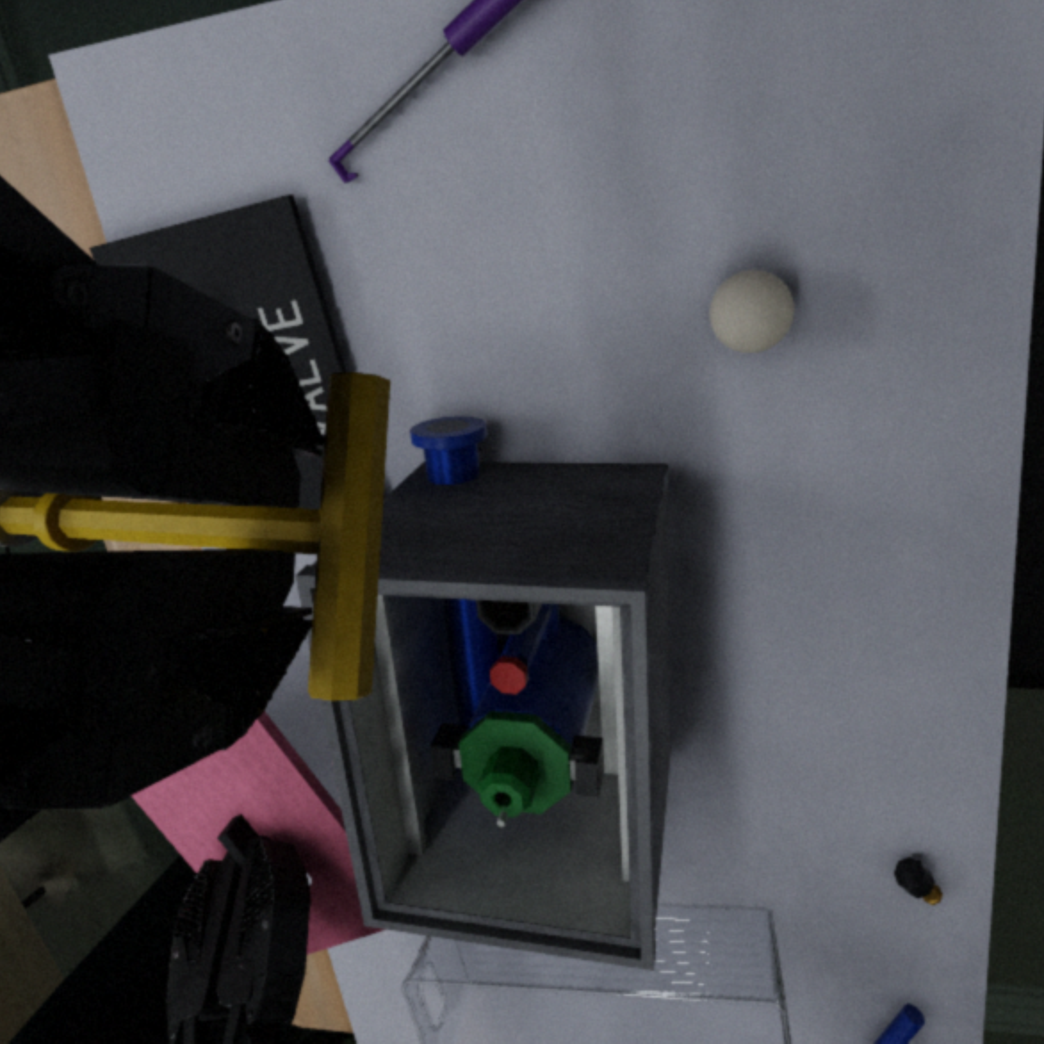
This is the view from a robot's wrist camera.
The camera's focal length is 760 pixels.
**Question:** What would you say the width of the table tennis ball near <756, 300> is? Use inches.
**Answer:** 1.5

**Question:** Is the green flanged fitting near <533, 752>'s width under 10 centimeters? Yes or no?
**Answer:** yes

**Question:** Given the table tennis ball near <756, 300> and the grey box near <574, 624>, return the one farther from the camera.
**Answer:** grey box

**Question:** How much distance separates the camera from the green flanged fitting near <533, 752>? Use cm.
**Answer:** 38.3

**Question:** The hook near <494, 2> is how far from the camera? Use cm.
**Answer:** 35.0

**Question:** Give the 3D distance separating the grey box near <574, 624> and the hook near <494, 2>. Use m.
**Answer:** 0.335

